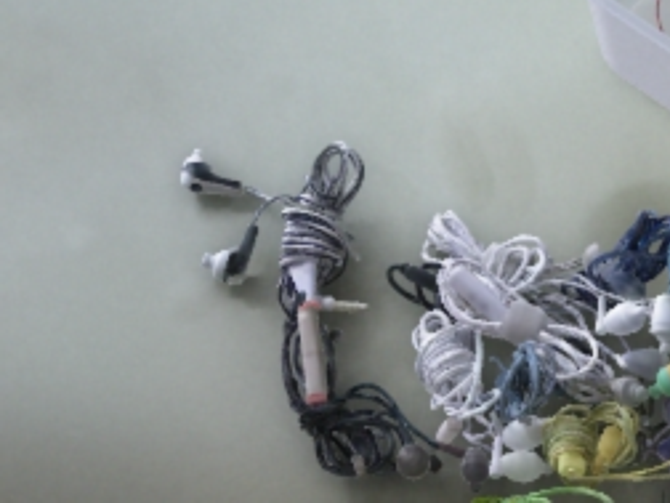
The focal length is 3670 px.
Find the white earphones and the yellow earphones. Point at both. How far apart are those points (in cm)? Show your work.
White earphones: pixel (482, 304), depth ≈ 135.4 cm
Yellow earphones: pixel (564, 451), depth ≈ 132.2 cm
Difference across the image ≈ 6.0 cm
Depth difference = 135.4 - 132.2 = 3.2 cm
Straight-line distance = sqrt(difference across the image^2 + depth difference^2) = sqrt(6.0^2 + 3.2^2) = 6.8 cm
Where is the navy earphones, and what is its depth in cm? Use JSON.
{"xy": [631, 286], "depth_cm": 136.4}
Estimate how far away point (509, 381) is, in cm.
132.7
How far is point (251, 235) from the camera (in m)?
1.41
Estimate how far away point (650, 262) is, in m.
1.37
